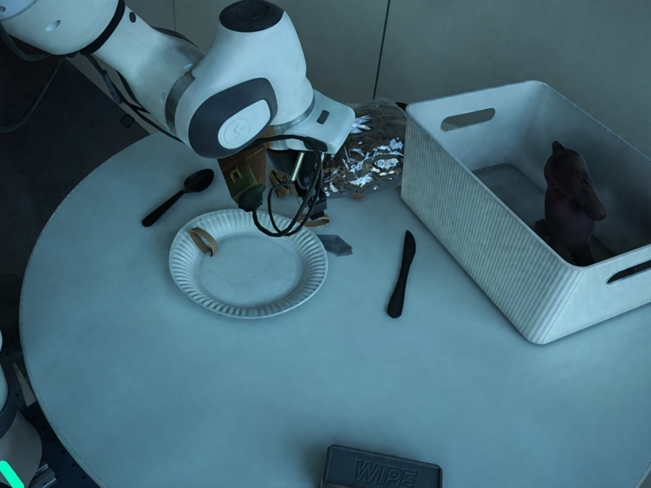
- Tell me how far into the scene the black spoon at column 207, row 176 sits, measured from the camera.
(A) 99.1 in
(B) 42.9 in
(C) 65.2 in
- (B)
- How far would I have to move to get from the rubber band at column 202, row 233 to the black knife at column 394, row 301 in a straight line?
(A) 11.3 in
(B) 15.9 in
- (A)
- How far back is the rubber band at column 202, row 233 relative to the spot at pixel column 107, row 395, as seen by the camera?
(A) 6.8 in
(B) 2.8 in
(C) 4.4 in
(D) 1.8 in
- (A)
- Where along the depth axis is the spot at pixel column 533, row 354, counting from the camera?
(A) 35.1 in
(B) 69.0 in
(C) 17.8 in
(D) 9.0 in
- (A)
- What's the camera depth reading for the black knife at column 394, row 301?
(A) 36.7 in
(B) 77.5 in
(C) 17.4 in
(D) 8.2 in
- (A)
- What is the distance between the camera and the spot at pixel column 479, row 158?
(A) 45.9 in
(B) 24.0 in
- (A)
